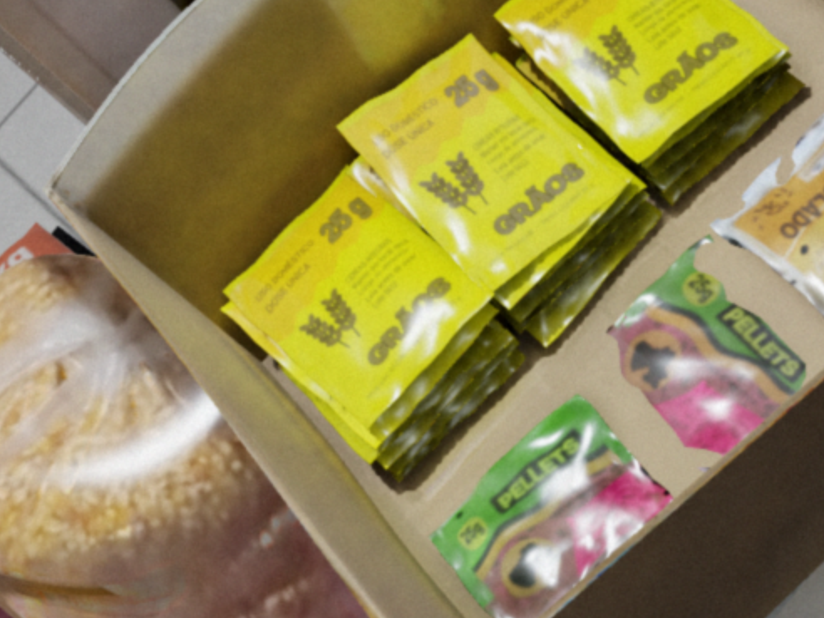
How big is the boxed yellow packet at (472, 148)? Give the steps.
Real size ≈ 10.2 cm
Edges: (407, 78), (559, 242)
Size in the image = √((559 - 407)² + (242 - 78)²) = 224 px
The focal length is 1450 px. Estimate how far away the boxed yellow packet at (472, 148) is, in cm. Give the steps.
Depth = focal length × real size / size in the image = 1450 × 10.2 / 224 = 66.0 cm
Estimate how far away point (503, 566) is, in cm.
60.6
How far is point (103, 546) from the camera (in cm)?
78.2
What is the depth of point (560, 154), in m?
0.631
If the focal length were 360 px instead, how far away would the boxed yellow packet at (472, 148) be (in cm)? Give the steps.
Depth = focal length × real size / size in the image = 360 × 10.2 / 224 = 16.4 cm
